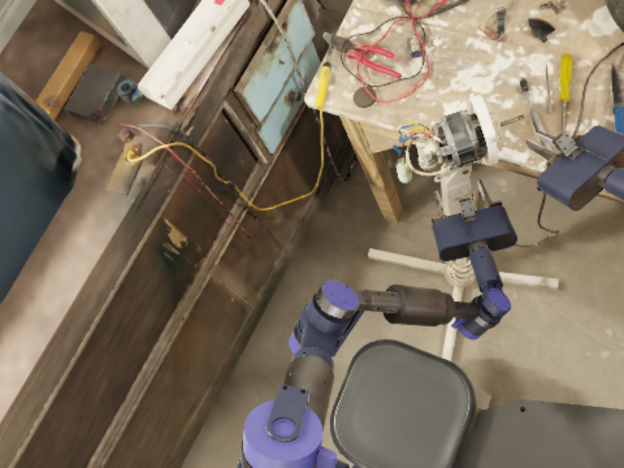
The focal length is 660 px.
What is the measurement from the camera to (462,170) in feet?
4.680

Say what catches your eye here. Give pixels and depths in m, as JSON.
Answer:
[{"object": "long yellowish brown block", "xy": [85, 55], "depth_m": 1.575}, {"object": "dark grey stool", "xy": [384, 419], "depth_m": 1.651}, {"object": "long white box", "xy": [186, 65], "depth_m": 1.455}, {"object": "dark grey box", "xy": [89, 98], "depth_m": 1.513}, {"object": "yellow soldering iron", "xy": [321, 87], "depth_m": 1.596}, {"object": "red handled pliers", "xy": [336, 42], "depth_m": 1.637}]

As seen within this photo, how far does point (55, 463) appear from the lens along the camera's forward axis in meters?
1.559

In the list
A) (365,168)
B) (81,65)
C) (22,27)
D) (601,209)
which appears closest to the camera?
(81,65)

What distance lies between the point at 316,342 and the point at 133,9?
82.1 centimetres

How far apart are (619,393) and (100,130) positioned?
1622mm

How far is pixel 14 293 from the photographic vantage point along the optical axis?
1.414 metres

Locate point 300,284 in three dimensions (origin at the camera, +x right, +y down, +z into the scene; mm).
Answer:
(-40, 178, 2357)

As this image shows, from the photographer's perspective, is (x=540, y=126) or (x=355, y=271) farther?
(x=355, y=271)

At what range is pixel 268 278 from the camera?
7.221 feet

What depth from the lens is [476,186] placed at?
7.553ft

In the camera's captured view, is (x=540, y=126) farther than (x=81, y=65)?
No

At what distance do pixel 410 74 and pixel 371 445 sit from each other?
2.957 feet

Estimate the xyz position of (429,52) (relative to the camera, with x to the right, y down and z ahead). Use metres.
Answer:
(0.276, -0.427, 1.572)

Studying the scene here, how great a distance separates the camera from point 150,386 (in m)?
1.794

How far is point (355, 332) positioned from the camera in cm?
224.6

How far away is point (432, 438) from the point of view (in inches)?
63.28

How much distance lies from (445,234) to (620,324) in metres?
0.941
